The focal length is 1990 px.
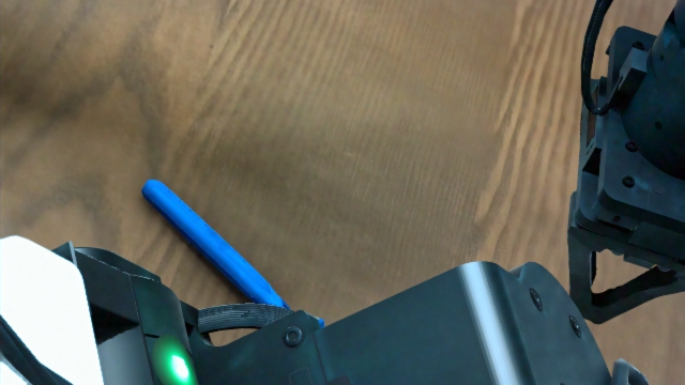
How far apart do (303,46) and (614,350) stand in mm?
250

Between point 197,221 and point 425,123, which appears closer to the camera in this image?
point 197,221

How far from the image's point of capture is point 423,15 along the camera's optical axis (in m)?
1.212

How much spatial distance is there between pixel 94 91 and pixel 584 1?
426mm

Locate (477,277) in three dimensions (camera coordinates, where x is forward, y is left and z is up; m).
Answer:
(0.478, -0.033, -0.020)

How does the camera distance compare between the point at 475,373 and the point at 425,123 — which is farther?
the point at 425,123

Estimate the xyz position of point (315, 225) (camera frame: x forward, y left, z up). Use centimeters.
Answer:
(105.8, 1.5, -1.7)

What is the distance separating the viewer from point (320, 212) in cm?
106.6

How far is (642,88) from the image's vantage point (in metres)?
0.787

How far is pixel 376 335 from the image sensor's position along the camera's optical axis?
484mm

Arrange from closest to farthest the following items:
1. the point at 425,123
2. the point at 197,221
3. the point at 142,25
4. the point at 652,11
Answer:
the point at 197,221 → the point at 142,25 → the point at 425,123 → the point at 652,11

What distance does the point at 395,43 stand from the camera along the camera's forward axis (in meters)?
1.181

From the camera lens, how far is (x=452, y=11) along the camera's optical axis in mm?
1231

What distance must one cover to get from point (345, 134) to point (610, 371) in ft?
0.668

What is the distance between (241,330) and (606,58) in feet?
1.364

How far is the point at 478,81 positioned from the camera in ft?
3.963

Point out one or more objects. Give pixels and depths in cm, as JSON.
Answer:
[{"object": "blue razor", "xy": [192, 220], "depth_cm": 98.7}]

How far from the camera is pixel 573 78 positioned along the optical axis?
1.267m
